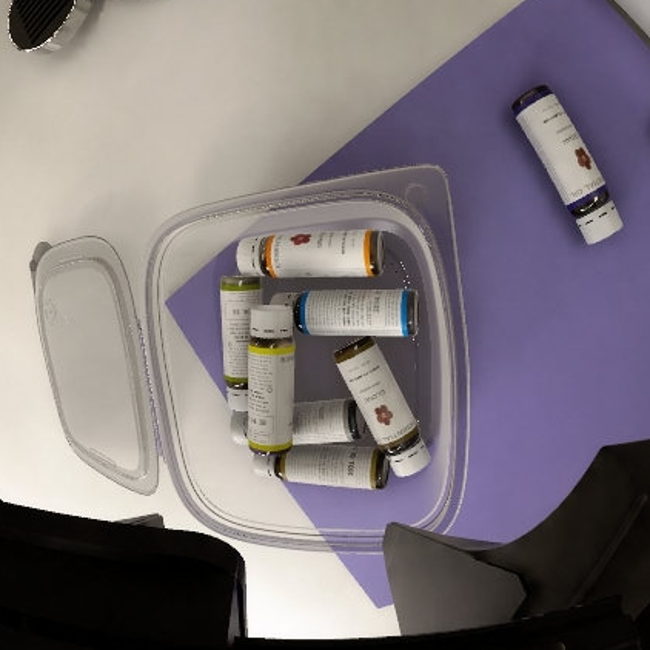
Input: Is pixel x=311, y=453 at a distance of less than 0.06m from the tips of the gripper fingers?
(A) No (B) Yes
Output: (A) No
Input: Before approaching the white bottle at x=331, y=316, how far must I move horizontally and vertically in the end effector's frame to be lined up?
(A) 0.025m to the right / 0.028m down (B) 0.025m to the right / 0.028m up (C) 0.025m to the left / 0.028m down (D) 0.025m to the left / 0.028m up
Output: (B) 0.025m to the right / 0.028m up
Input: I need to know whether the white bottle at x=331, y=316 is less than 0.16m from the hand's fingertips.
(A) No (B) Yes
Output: (B) Yes
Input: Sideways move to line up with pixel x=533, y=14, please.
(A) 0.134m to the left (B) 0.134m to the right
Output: (B) 0.134m to the right
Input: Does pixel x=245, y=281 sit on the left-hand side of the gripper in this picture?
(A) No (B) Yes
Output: (B) Yes
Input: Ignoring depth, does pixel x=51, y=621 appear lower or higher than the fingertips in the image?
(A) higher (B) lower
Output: (B) lower
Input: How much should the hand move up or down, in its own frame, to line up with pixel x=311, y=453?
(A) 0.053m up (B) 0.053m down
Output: (B) 0.053m down
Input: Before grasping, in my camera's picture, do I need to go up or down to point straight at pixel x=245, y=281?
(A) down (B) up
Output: (B) up
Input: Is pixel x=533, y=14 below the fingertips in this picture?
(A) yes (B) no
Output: (B) no
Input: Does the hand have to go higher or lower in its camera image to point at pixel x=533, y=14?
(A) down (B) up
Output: (B) up
